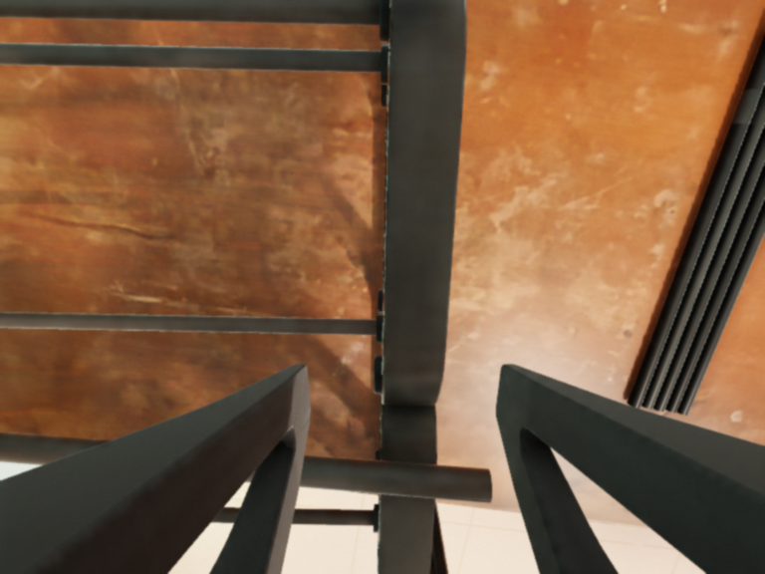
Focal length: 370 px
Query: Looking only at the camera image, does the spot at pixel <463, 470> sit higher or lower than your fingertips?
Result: Lower.
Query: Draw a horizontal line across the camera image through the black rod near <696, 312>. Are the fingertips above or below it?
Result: Below.
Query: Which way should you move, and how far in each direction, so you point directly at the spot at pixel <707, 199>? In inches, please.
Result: Right by 10.2 in, up by 0.6 in.
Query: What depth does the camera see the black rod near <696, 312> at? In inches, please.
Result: About 12.7 in.
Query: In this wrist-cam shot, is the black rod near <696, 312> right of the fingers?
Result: Yes.
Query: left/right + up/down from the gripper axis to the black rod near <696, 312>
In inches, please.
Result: Right by 10.6 in, down by 3.1 in.
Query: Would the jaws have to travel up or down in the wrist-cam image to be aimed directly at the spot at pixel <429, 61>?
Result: Up.
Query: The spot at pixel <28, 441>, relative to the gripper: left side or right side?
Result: Left.
